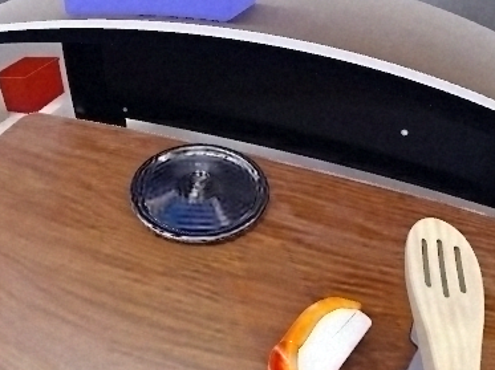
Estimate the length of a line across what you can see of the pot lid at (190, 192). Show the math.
Physical size ≈ 9.7 cm
Edge pixels: (128, 192), (269, 192)
Size in pixels = 269 - 128 = 141 px
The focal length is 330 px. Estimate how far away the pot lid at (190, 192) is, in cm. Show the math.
Distance = focal length · physical size / size in pixels = 330 · 9.7 / 141 = 22.7 cm
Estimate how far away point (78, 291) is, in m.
0.159
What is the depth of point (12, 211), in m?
0.191
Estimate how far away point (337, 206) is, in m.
0.231
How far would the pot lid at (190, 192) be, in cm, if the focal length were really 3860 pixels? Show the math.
Distance = focal length · physical size / size in pixels = 3860 · 9.7 / 141 = 265.5 cm
